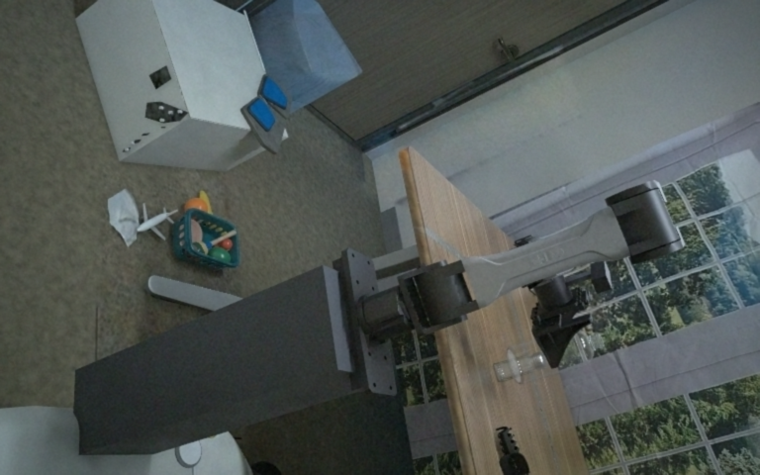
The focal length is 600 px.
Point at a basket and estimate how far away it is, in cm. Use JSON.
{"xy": [228, 228], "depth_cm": 191.6}
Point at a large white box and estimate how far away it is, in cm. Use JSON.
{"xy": [160, 76], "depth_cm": 163.1}
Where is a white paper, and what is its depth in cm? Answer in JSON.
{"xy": [124, 213], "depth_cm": 165.2}
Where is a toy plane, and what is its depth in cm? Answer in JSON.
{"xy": [145, 226], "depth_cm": 166.6}
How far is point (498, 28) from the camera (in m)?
2.65
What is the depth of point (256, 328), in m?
0.81
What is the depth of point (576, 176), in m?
2.66
